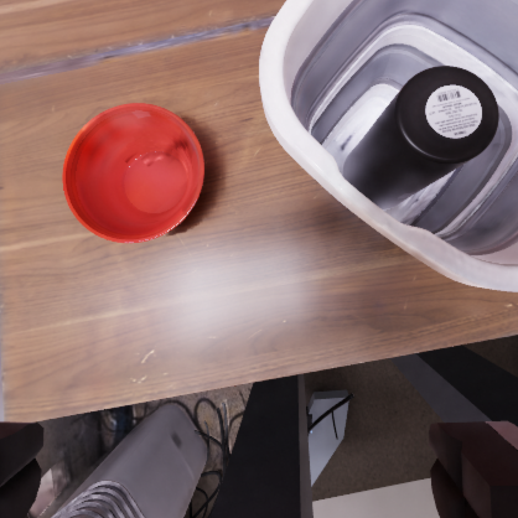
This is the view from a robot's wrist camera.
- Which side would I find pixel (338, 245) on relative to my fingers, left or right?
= right
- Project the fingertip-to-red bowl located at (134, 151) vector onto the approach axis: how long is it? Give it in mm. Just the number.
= 291
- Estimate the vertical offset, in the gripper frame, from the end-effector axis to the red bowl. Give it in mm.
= up by 162
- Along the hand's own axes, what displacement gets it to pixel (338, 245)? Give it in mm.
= right by 74; up by 40; forward by 294
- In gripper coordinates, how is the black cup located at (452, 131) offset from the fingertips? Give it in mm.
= right by 122; up by 118; forward by 120
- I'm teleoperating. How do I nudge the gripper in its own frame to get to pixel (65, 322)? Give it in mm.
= left by 273; down by 57; forward by 301
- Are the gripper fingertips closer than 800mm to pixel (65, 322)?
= Yes.
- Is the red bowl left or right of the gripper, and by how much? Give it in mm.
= left by 190
